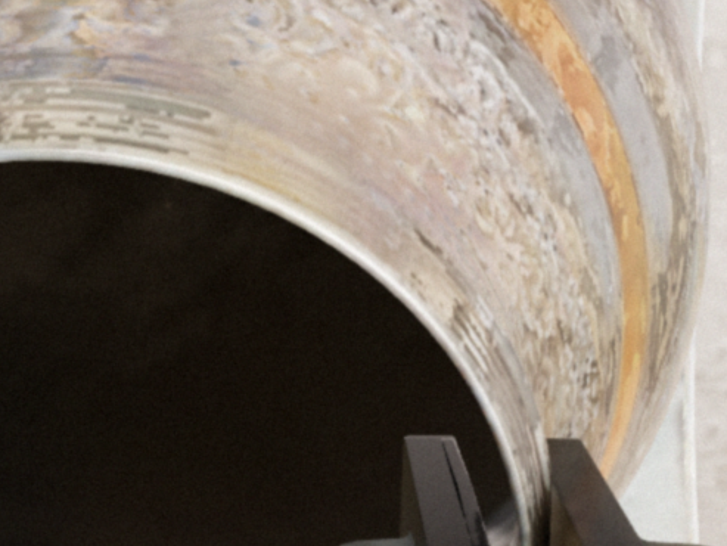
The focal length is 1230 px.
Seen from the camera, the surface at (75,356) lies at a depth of 31.6 centimeters.
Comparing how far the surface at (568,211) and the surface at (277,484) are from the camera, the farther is the surface at (277,484).
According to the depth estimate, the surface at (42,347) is 31.5 centimeters from the camera.
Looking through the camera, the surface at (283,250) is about 31.2 centimeters away.
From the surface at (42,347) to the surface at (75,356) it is 0.9 centimeters.
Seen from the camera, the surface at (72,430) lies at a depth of 32.3 centimeters.
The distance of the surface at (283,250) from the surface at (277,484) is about 6.7 centimeters.
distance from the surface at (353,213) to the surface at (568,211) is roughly 6.4 centimeters
